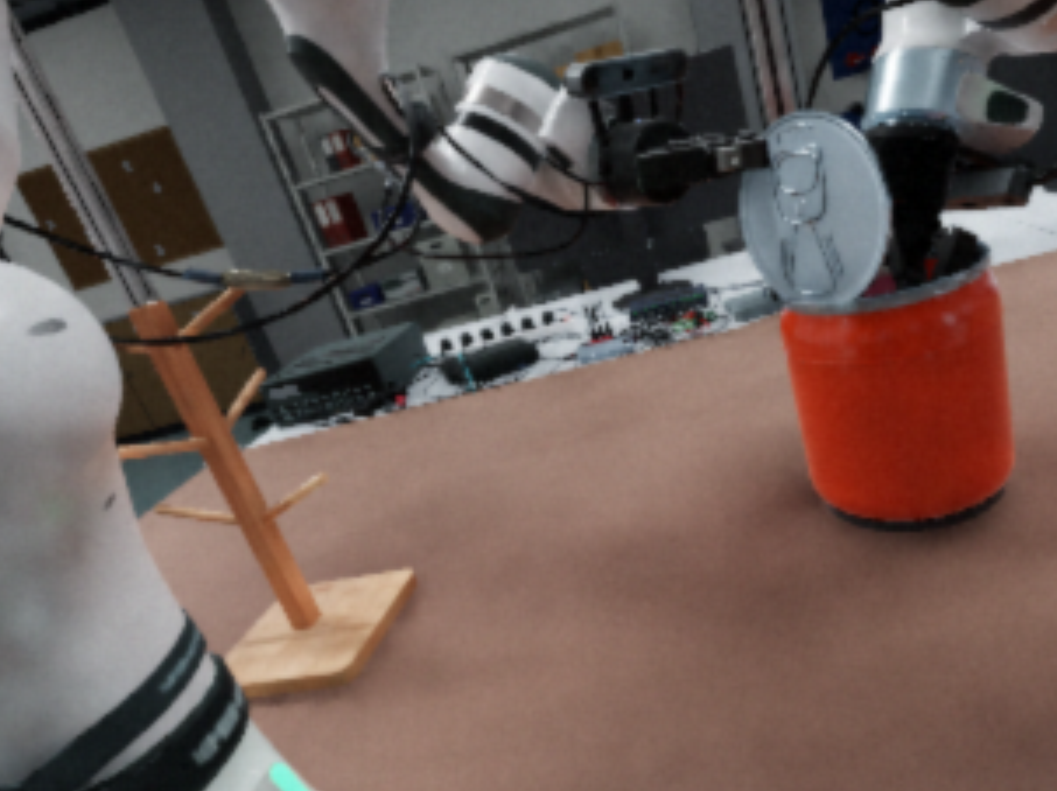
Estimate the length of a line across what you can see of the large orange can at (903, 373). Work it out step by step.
Actual span ≈ 33.8 cm
Edges: (831, 115), (946, 527)
Apparent span = √((946 − 831)² + (527 − 115)²) = 428 px
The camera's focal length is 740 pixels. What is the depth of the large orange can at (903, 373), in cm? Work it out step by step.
Depth = focal length × actual span ÷ apparent span = 740 × 33.8 ÷ 428 = 58.4 cm
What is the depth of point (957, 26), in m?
0.555
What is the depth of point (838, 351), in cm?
57.3
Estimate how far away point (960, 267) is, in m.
0.563
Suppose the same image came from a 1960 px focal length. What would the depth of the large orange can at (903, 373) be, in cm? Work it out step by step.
Depth = focal length × actual span ÷ apparent span = 1960 × 33.8 ÷ 428 = 154.8 cm
